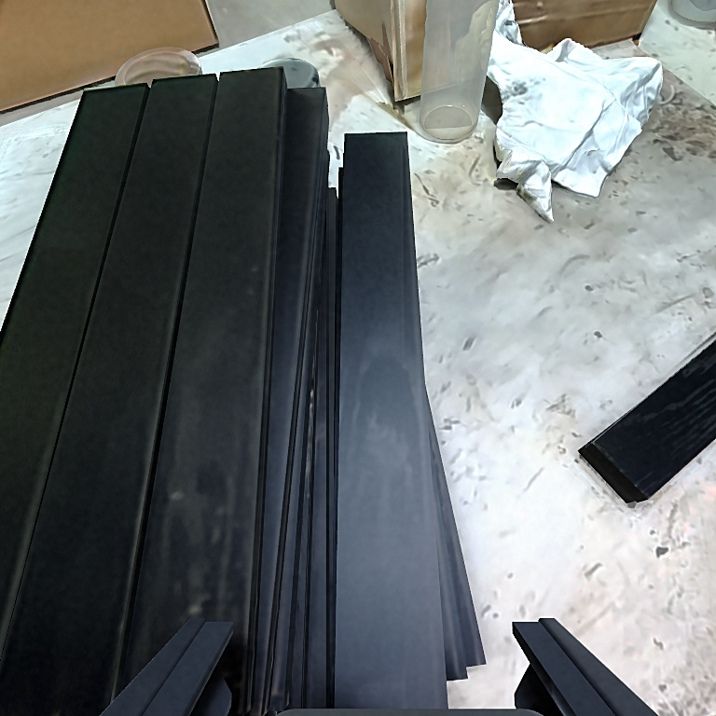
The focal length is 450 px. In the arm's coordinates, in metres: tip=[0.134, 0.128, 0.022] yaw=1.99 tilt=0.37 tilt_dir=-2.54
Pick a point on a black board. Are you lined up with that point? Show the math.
Black board: at (367, 657)
Spot straight below the gripper: (378, 615)
Offset right in the picture ~ -0.005 m
Offset up in the picture ~ -0.016 m
Picture right, in the arm's axes = (cos(yaw), sin(yaw)) = (cos(1.99), sin(1.99)) = (-0.407, 0.913)
Picture up, in the arm's axes = (-sin(yaw), cos(yaw)) = (-0.913, -0.407)
Move = offset right * picture right + offset up * picture up = -0.005 * (-0.407, 0.913) + (-0.016) * (-0.913, -0.407) = (0.017, 0.002) m
New position = tip + move = (0.134, 0.128) + (0.017, 0.002) = (0.151, 0.130) m
Distance to move = sqrt(0.017**2 + 0.002**2) = 0.017 m
Lined up (within 0.02 m)? 0.017 < 0.02, so yes
